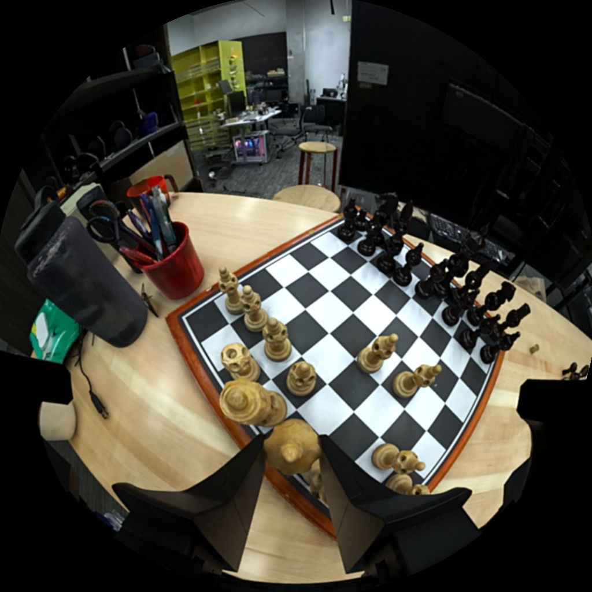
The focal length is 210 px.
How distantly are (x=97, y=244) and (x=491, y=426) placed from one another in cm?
72.6

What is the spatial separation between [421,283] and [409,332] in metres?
0.07

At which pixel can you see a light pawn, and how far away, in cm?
[254,310], 19.1 cm

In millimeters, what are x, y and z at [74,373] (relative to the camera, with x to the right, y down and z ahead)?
(-374, 130, 188)

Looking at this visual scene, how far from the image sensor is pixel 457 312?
209 millimetres

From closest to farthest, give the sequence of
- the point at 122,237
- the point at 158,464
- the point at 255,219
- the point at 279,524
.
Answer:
the point at 279,524, the point at 158,464, the point at 122,237, the point at 255,219

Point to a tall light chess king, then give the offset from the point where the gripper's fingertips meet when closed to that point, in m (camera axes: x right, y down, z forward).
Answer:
(289, 457), offset (0.000, -0.018, -0.031)

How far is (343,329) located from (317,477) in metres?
0.15

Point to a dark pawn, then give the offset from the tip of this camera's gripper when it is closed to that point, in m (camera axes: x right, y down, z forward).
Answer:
[438,269], offset (0.172, -0.110, 0.114)

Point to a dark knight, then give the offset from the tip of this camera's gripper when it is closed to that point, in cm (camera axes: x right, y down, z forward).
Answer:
(507, 288), offset (26.0, -8.7, 6.7)

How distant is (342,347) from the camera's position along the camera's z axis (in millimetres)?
214

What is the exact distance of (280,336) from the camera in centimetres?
16.7

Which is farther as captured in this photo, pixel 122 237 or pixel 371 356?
pixel 122 237

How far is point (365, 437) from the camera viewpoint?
0.529 feet

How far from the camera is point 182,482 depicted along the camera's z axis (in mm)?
140

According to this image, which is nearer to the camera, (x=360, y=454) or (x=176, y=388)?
(x=360, y=454)

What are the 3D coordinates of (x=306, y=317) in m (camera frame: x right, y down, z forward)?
(0.012, 0.024, 0.234)

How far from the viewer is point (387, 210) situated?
0.25 meters

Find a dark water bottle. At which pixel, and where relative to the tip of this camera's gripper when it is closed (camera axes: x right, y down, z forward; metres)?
(84, 287), offset (-0.213, -0.087, 0.040)

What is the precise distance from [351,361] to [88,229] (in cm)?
34.7

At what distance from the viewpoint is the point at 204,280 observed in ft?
0.94

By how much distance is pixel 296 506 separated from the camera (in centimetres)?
12.4
